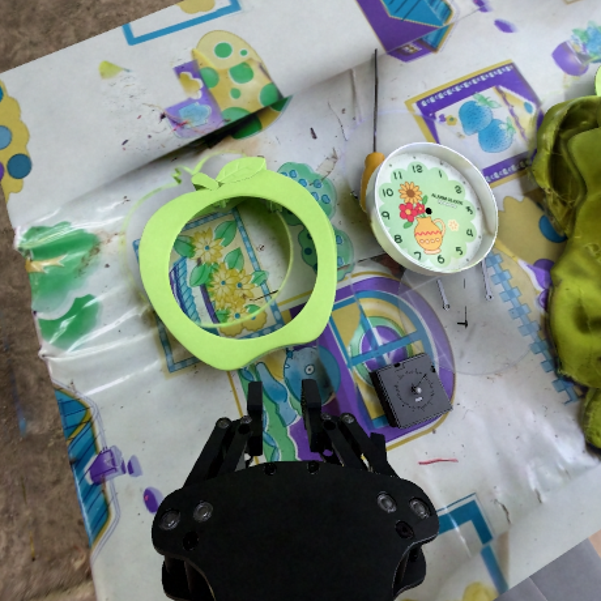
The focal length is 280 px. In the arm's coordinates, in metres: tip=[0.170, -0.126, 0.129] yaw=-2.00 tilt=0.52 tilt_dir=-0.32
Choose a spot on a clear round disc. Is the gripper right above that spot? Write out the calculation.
Clear round disc: at (425, 325)
Where the gripper would land: (282, 373)
Offset right in the picture ≈ 0.128 m
Offset up in the picture ≈ 0.039 m
Picture right, in the arm's axes = (cos(yaw), sin(yaw)) = (cos(-2.00), sin(-2.00)) = (-0.416, -0.909)
Picture up, in the arm's axes = (-sin(yaw), cos(yaw)) = (0.909, -0.416)
Move = offset right × picture right + offset up × picture up = 0.128 × (-0.416, -0.909) + 0.039 × (0.909, -0.416) = (-0.018, -0.133) m
Target = tip + move = (0.170, -0.126) + (-0.018, -0.133) = (0.152, -0.259) m
Distance to move = √((-0.018)² + (-0.133)²) = 0.134 m
Lined up (within 0.02 m)? 0.134 ≥ 0.02, so no
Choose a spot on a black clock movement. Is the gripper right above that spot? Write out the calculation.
Black clock movement: at (409, 400)
Where the gripper would land: (282, 373)
Offset right in the picture ≈ 0.101 m
Offset up in the picture ≈ -0.020 m
Picture right, in the arm's axes = (cos(yaw), sin(yaw)) = (cos(-2.00), sin(-2.00)) = (-0.416, -0.909)
Picture up, in the arm's axes = (-sin(yaw), cos(yaw)) = (0.909, -0.416)
Move = offset right × picture right + offset up × picture up = 0.101 × (-0.416, -0.909) + (-0.020) × (0.909, -0.416) = (-0.060, -0.083) m
Target = tip + move = (0.170, -0.126) + (-0.060, -0.083) = (0.110, -0.209) m
Distance to move = √((-0.060)² + (-0.083)²) = 0.102 m
Lined up (within 0.02 m)? 0.102 ≥ 0.02, so no
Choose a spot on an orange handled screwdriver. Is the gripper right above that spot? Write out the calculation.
Orange handled screwdriver: at (370, 160)
Where the gripper would land: (282, 373)
Offset right in the picture ≈ 0.088 m
Offset up in the picture ≈ 0.193 m
Picture right, in the arm's axes = (cos(yaw), sin(yaw)) = (cos(-2.00), sin(-2.00)) = (-0.416, -0.909)
Picture up, in the arm's axes = (-sin(yaw), cos(yaw)) = (0.909, -0.416)
Move = offset right × picture right + offset up × picture up = 0.088 × (-0.416, -0.909) + 0.193 × (0.909, -0.416) = (0.139, -0.160) m
Target = tip + move = (0.170, -0.126) + (0.139, -0.160) = (0.309, -0.286) m
Distance to move = √(0.139² + (-0.160)²) = 0.212 m
Lined up (within 0.02 m)? 0.212 ≥ 0.02, so no
